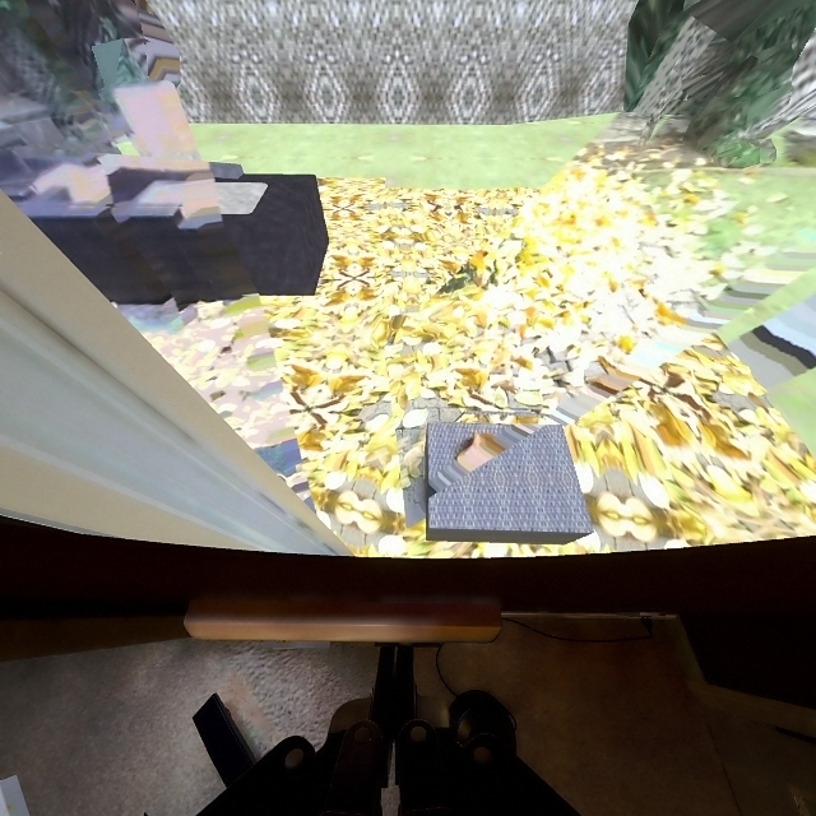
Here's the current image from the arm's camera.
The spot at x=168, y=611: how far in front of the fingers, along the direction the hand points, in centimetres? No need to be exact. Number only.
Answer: 7
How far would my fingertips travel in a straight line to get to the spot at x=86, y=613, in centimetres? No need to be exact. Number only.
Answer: 15
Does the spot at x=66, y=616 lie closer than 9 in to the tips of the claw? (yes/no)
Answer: Yes
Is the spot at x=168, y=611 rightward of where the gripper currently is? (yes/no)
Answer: No
